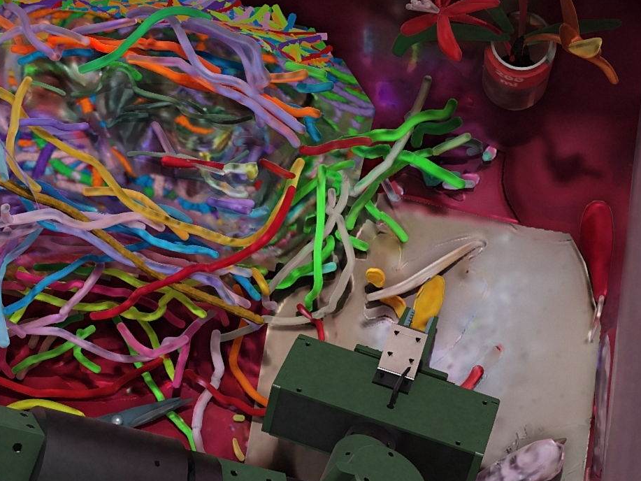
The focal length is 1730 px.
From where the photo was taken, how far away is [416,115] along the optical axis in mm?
1350

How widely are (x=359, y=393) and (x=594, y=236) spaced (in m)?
0.25

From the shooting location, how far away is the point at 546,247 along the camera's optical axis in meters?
1.35

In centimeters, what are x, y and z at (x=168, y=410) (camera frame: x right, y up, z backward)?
(-11.7, -13.1, -133.6)

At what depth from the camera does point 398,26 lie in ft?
4.60

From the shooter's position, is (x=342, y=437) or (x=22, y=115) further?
(x=22, y=115)

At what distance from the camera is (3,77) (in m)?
1.29

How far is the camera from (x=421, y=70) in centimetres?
139.2

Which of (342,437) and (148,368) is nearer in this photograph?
(342,437)

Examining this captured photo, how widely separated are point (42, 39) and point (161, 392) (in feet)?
0.94

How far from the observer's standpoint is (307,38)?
1375mm

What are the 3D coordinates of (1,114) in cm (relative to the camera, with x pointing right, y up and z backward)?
(-23.7, 9.4, -128.3)

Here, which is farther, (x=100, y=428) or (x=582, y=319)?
(x=582, y=319)

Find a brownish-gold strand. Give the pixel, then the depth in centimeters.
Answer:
(15, 189), 124.4 centimeters

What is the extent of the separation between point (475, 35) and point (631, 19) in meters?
0.17

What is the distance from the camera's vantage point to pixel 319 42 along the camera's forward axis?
140.1cm

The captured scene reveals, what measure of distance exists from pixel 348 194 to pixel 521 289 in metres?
0.15

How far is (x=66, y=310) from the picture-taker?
1304 mm

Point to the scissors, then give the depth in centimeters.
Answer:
(128,419), 133.7 centimeters
